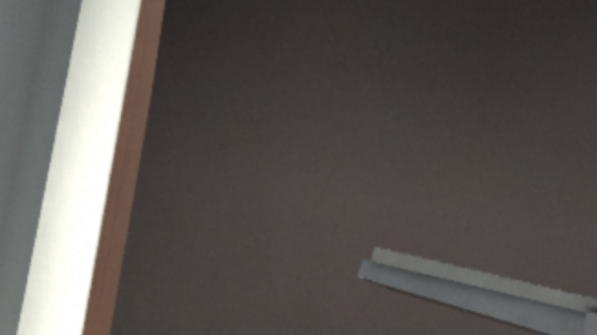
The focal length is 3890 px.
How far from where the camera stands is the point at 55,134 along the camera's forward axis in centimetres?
78.0

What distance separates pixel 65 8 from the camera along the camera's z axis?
791mm

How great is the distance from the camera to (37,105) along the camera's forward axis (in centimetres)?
78.3

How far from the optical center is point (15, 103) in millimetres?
782

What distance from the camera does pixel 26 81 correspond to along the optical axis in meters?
0.785

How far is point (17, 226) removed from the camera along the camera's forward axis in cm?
77.3

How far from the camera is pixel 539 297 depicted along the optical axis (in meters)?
0.730

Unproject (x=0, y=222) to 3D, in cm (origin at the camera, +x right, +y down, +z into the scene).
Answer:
(-5.9, 1.1, 77.4)

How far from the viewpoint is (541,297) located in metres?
0.730

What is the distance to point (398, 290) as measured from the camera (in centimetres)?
75.3

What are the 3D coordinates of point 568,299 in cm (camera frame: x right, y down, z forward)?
(5.0, 2.5, 72.6)
